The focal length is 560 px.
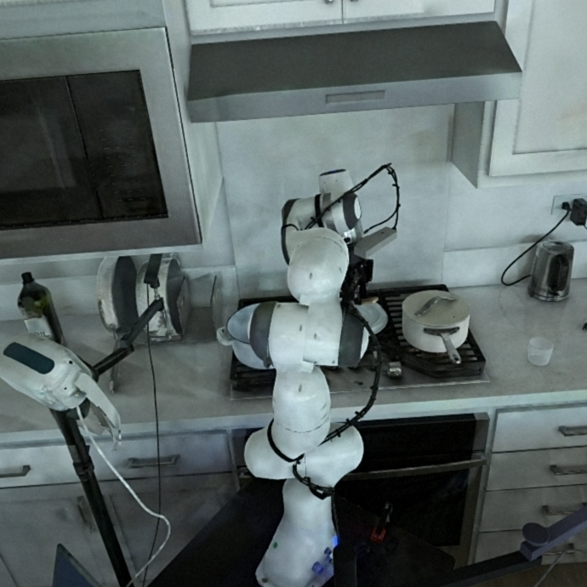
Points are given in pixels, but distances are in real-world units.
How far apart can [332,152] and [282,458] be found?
109.3 cm

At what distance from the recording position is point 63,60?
1146mm

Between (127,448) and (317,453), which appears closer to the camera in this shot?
(317,453)

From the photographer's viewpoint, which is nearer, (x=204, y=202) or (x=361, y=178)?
(x=204, y=202)

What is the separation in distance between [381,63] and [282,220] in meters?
0.435

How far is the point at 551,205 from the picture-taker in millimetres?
1987

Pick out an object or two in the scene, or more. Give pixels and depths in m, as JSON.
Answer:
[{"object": "oil bottle", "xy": [32, 308], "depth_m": 1.821}, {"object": "stove grate", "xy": [442, 287], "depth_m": 2.025}, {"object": "drawer", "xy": [197, 455], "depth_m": 1.668}]

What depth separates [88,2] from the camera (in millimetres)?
1121

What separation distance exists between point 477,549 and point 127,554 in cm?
121.3

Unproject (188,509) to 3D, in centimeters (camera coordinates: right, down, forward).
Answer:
(-34.1, 70.0, 179.6)

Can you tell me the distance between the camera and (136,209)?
1.312 metres

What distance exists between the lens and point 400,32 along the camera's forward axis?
1.382 m

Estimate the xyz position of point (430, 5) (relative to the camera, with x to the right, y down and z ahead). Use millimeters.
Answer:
(333, -701, 1372)

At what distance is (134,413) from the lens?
5.280 ft

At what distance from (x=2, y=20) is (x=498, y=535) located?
2.033 m

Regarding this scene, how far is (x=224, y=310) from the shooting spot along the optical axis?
2.077 metres

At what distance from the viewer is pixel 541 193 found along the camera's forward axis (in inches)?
77.32
